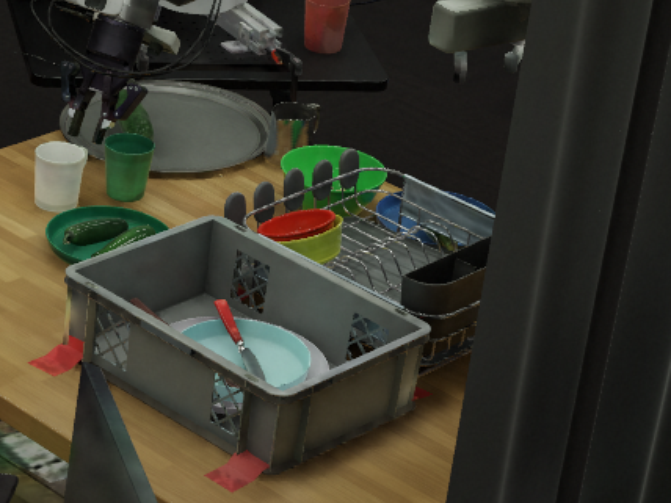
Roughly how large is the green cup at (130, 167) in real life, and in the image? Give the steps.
Actual span ≈ 10.6 cm
Edges: (130, 133), (130, 201)
Apparent span = 201 - 133 = 68 px
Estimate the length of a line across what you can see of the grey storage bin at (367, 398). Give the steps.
Actual span ≈ 44.8 cm
Edges: (83, 261), (389, 421)
Apparent span = √((389 - 83)² + (421 - 261)²) = 345 px
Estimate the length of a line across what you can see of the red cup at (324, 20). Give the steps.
Actual span ≈ 6.9 cm
Edges: (305, 20), (346, 22)
Apparent span = √((346 - 305)² + (22 - 20)²) = 41 px
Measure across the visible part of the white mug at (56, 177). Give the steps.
Actual span ≈ 6.8 cm
Edges: (34, 177), (81, 177)
Apparent span = 81 - 34 = 47 px
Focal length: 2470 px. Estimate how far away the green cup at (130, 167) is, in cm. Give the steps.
Depth = focal length · actual span / apparent span = 2470 · 10.6 / 68 = 385.0 cm
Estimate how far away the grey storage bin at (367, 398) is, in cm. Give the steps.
Depth = focal length · actual span / apparent span = 2470 · 44.8 / 345 = 320.7 cm
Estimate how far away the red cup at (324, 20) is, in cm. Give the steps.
Depth = focal length · actual span / apparent span = 2470 · 6.9 / 41 = 415.7 cm
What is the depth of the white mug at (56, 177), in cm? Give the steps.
Depth = focal length · actual span / apparent span = 2470 · 6.8 / 47 = 357.4 cm
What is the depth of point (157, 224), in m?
3.575
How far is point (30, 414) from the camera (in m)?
3.116
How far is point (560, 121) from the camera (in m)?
1.716
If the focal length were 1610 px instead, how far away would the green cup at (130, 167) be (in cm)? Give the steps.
Depth = focal length · actual span / apparent span = 1610 · 10.6 / 68 = 251.0 cm
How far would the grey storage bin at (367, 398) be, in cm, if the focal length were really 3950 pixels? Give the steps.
Depth = focal length · actual span / apparent span = 3950 · 44.8 / 345 = 512.9 cm
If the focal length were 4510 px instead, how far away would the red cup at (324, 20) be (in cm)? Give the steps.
Depth = focal length · actual span / apparent span = 4510 · 6.9 / 41 = 759.0 cm
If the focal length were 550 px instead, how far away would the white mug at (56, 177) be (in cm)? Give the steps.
Depth = focal length · actual span / apparent span = 550 · 6.8 / 47 = 79.6 cm
